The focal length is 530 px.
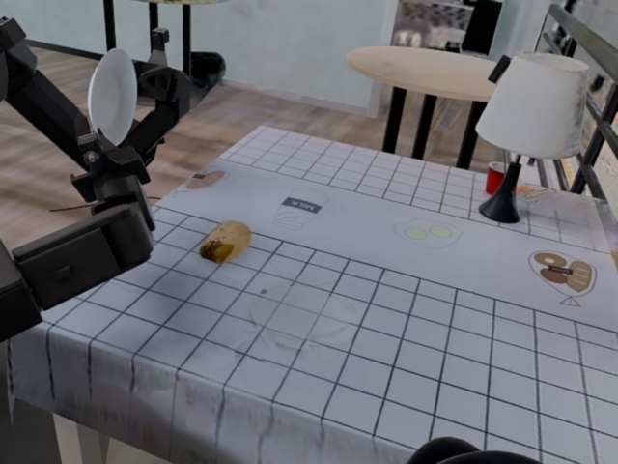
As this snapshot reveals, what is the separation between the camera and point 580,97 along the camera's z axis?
1.071 m

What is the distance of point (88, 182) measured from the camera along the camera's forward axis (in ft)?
2.561

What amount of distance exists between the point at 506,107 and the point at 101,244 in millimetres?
844

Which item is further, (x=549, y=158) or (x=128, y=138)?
(x=128, y=138)

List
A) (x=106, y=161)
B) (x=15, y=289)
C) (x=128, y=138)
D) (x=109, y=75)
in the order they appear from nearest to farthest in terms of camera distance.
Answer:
(x=15, y=289)
(x=106, y=161)
(x=109, y=75)
(x=128, y=138)

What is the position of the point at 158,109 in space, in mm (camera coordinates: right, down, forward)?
(-333, -271, 1184)

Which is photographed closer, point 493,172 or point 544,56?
point 544,56

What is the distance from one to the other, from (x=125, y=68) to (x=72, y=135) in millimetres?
400

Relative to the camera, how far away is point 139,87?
3.566ft

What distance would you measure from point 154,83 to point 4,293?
2.095 ft

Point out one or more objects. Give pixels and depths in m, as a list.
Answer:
- table lamp (542, 83): 1.056 m
- white plate (112, 100): 0.894 m

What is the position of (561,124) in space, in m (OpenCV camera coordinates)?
(0.507, -0.216, 1.073)

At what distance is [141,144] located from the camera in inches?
49.00

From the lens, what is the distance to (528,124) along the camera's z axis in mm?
1083

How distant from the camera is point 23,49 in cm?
112.8

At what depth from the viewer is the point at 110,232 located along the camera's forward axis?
68.5 centimetres

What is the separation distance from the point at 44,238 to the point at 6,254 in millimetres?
66

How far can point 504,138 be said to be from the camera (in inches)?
43.86
